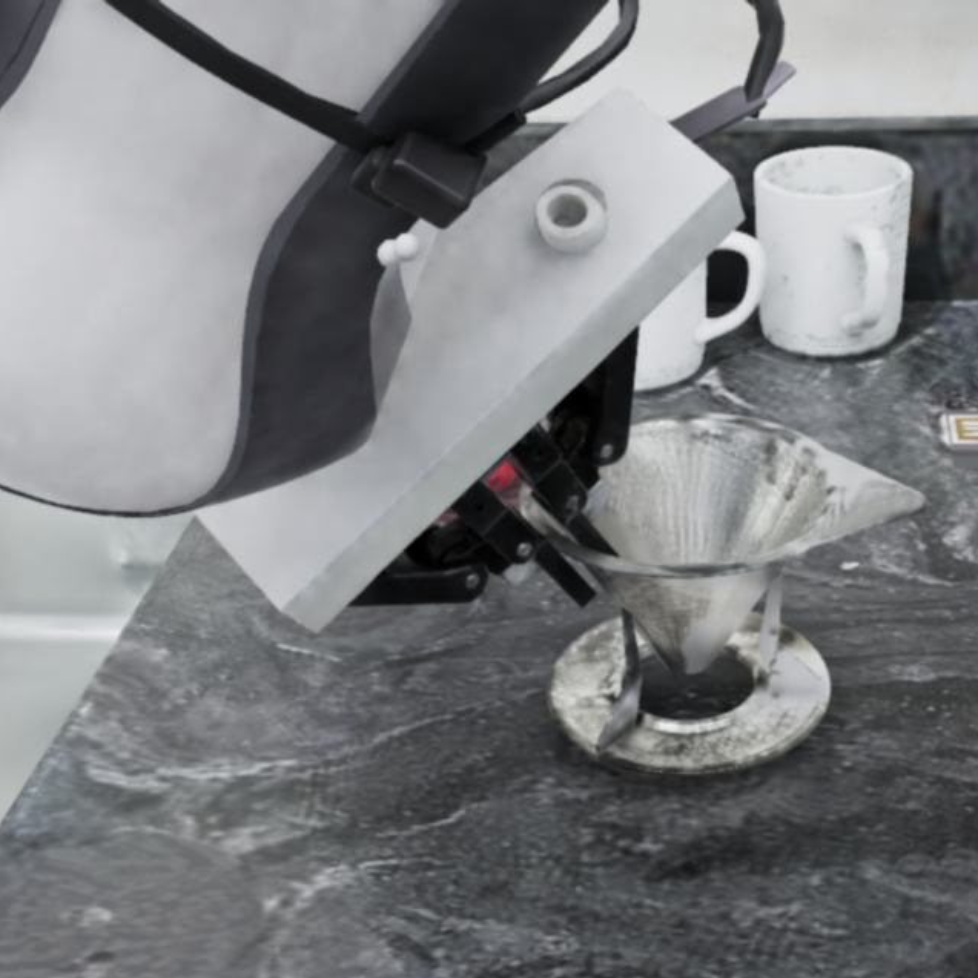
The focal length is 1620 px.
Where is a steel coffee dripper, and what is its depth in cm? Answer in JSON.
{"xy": [685, 578], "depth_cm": 49.2}
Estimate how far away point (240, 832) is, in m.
0.550
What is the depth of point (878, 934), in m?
0.496
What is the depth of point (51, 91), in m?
0.180
